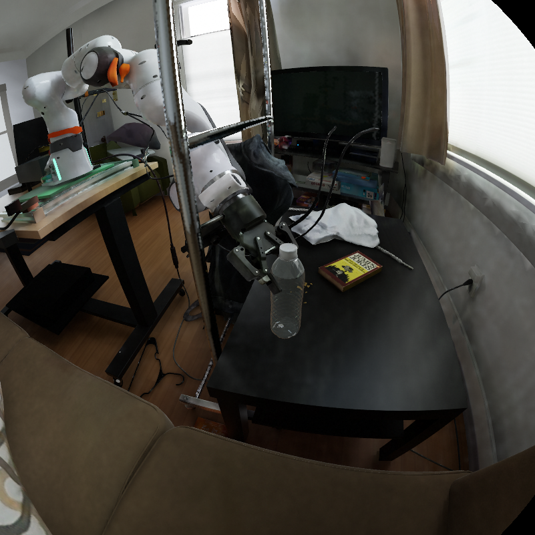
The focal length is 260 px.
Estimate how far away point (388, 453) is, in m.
0.562
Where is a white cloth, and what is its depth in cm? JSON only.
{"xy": [336, 220], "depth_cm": 88.1}
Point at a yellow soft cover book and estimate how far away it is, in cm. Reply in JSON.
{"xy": [340, 272], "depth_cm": 69.4}
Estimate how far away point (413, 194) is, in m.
1.551
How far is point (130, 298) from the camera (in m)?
0.999
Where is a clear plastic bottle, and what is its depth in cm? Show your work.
Pixel: (282, 306)
Endpoints: (270, 297), (303, 297)
Size in pixels = 303 − 270 = 33 px
Actual size ≈ 5.9 cm
Depth = focal length × actual size / size in pixels = 260 × 5.9 / 33 = 46.5 cm
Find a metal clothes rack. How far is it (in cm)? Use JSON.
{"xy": [168, 65], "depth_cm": 22.3}
